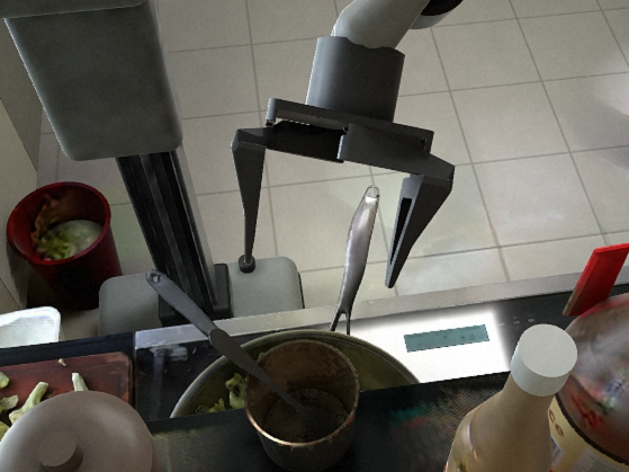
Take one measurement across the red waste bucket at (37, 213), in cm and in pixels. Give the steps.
Physical size ~ 23.5 cm
Edge pixels: (37, 274), (110, 206)
Size in pixels = sqrt((110 - 37)**2 + (274 - 206)**2) = 100 px
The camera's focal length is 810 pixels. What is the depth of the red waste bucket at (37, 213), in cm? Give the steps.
Distance from the camera = focal length * physical size / size in pixels = 810 * 23.5 / 100 = 190.3 cm
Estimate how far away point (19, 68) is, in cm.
218.3
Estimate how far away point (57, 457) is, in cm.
38.6
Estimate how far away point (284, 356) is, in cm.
56.9
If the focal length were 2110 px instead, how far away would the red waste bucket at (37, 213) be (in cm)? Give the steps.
Distance from the camera = focal length * physical size / size in pixels = 2110 * 23.5 / 100 = 495.9 cm
